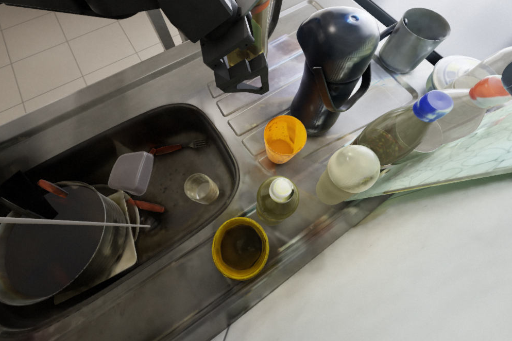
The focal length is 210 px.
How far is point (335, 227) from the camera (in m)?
0.396
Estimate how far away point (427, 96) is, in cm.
24.9
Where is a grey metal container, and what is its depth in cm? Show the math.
Position in the image: (422, 23)
Edges: (396, 22), (427, 56)
Apparent size = sqrt((427 - 396)^2 + (56 - 22)^2) = 46 px
Actual size ≈ 11.5 cm
Distance from the camera = focal length * actual size / apparent size = 210 * 11.5 / 46 = 52.5 cm
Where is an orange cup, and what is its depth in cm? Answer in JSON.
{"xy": [279, 134], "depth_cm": 49.5}
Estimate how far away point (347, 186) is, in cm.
32.1
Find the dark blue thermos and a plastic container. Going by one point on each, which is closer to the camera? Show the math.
Dark blue thermos: at (330, 40), depth ≈ 30.7 cm
Plastic container: at (132, 179), depth ≈ 59.1 cm
Depths: 30.7 < 59.1
Closer to the camera: dark blue thermos
